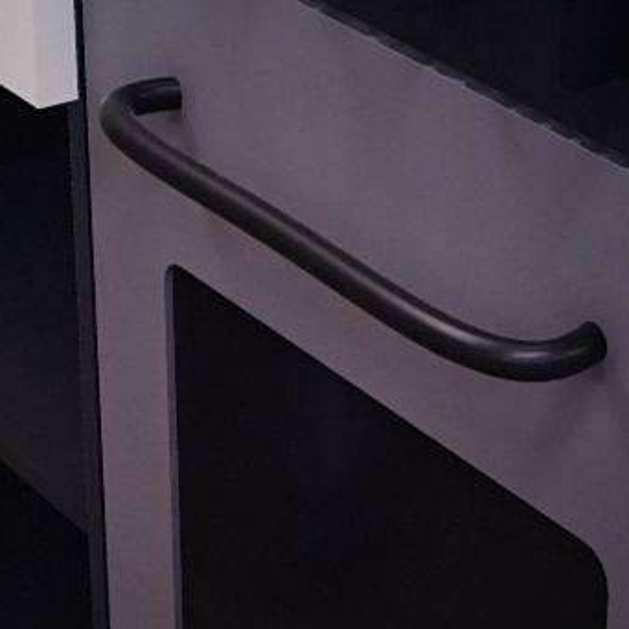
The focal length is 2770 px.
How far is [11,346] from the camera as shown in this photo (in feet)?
3.492

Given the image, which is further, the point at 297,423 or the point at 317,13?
the point at 297,423

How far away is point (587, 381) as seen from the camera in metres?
0.648

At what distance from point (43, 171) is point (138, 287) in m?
0.394

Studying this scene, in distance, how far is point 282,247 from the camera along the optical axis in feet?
2.256

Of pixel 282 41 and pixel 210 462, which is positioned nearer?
pixel 282 41

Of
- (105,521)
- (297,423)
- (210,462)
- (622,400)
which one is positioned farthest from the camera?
(105,521)

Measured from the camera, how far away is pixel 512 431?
68.0cm

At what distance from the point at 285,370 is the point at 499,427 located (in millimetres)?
105

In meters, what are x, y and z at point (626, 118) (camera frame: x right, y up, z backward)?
(0.069, 0.043, -0.610)

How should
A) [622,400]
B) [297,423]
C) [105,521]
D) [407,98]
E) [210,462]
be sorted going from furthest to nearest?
1. [105,521]
2. [210,462]
3. [297,423]
4. [407,98]
5. [622,400]

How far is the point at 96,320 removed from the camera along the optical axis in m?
0.863

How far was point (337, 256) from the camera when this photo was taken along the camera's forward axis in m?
0.673

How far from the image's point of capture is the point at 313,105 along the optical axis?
28.32 inches

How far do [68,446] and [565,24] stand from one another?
1.459ft

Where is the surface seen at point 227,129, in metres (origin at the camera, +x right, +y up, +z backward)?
(-0.024, 0.051, -0.761)

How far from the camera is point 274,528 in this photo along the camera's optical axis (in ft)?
2.635

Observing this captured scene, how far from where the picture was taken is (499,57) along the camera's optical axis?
64.4cm

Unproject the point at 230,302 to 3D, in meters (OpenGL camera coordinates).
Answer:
(-0.024, 0.003, -0.790)

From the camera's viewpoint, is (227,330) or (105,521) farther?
(105,521)

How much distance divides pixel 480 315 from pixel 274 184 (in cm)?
9.2

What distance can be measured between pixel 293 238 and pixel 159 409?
0.548ft

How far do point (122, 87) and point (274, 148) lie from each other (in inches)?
2.20
